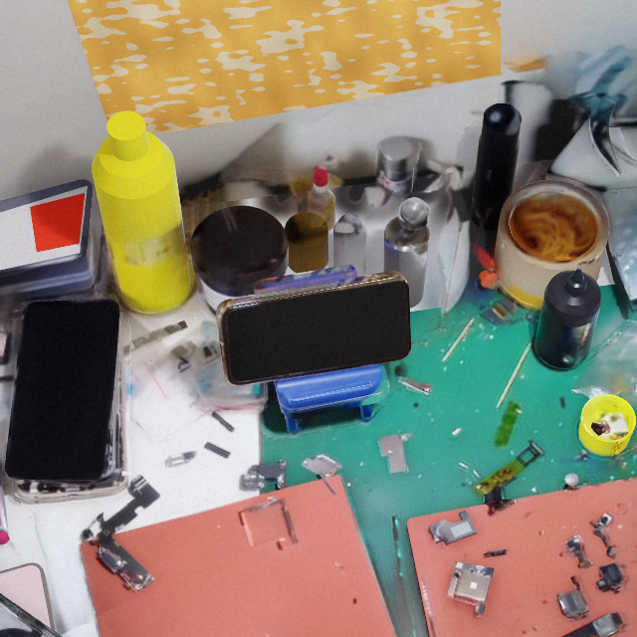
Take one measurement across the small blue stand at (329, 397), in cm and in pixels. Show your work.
Real size: about 8.0 cm
Edges: (279, 407), (389, 386)
Size in the image = sqrt((389 - 279)^2 + (407 - 386)^2) = 112 px
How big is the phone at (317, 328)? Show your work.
Real size: about 13.8 cm
Edges: (219, 345), (410, 313)
Size in the image = sqrt((410 - 219)^2 + (345 - 313)^2) = 194 px
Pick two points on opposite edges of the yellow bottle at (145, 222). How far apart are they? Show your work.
Real size: about 5.6 cm
Edges: (104, 228), (182, 217)
Size in the image = sqrt((182 - 104)^2 + (228 - 217)^2) = 79 px
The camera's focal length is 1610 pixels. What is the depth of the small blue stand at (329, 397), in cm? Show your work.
Depth = focal length * real size / size in the image = 1610 * 8.0 / 112 = 115.0 cm
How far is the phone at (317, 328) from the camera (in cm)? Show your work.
Depth = focal length * real size / size in the image = 1610 * 13.8 / 194 = 114.5 cm
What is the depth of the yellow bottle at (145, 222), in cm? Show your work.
Depth = focal length * real size / size in the image = 1610 * 5.6 / 79 = 114.1 cm
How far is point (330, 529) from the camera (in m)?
1.158
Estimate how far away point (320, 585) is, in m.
1.134
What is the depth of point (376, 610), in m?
1.127
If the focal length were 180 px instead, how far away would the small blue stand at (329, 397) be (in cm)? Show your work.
Depth = focal length * real size / size in the image = 180 * 8.0 / 112 = 12.9 cm
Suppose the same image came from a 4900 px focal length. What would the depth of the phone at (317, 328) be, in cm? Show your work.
Depth = focal length * real size / size in the image = 4900 * 13.8 / 194 = 348.6 cm
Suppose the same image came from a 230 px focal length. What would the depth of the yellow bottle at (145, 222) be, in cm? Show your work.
Depth = focal length * real size / size in the image = 230 * 5.6 / 79 = 16.3 cm
